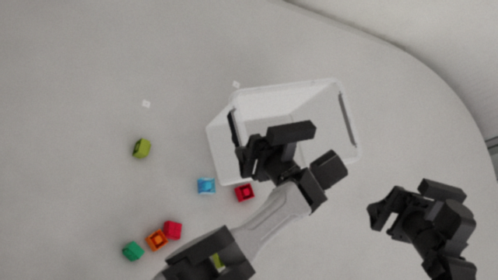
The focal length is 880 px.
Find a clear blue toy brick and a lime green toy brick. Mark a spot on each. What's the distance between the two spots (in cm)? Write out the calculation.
Clear blue toy brick: at (205, 186), depth ≈ 184.9 cm
Lime green toy brick: at (142, 150), depth ≈ 178.8 cm
Offset in the image plane ≈ 14.5 cm
Depth offset = 184.9 - 178.8 = 6.1 cm
Distance = √(offset in the image plane² + depth offset²) = √(14.5² + 6.1²) = 15.7 cm
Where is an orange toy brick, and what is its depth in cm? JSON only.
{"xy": [154, 237], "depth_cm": 176.3}
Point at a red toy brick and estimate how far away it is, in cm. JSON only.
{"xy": [171, 233], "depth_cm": 177.8}
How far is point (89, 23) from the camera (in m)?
1.84
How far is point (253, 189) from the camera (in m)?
1.93
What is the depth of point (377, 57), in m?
2.23
